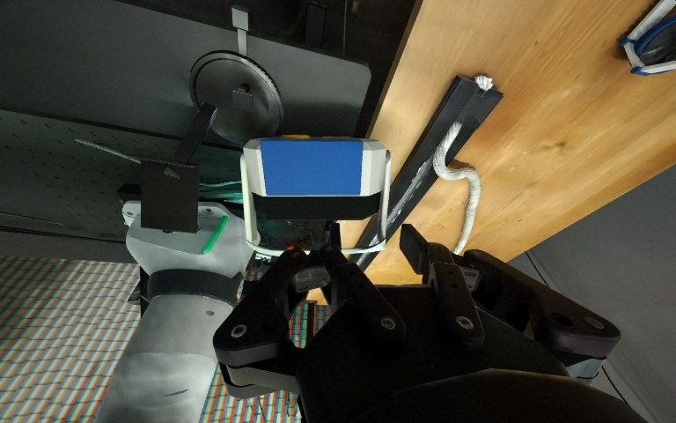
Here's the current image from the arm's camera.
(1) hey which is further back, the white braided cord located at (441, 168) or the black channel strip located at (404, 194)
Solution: black channel strip
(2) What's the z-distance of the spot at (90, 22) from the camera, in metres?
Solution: 0.214
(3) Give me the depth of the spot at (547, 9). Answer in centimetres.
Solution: 23.0
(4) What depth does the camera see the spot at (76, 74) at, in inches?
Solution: 9.7
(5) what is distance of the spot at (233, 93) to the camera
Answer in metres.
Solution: 0.225
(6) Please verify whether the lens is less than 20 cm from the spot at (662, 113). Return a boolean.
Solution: false
